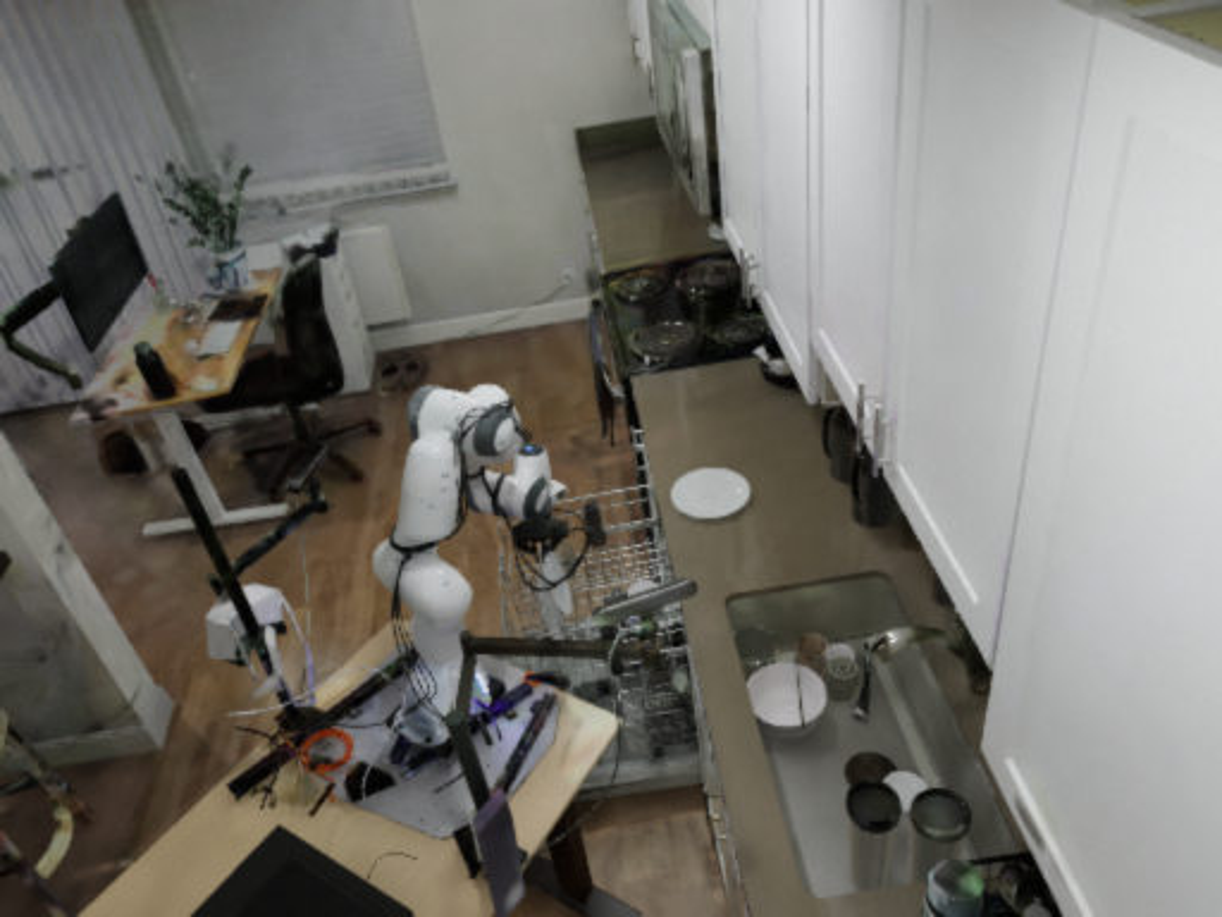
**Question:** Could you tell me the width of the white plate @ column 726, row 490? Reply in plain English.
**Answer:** To fit around the white plate @ column 726, row 490, the fingers should spread 0.6 feet.

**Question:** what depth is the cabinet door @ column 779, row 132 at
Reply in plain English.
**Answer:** Judging by eye, the cabinet door @ column 779, row 132 is 6.2 feet from the camera.

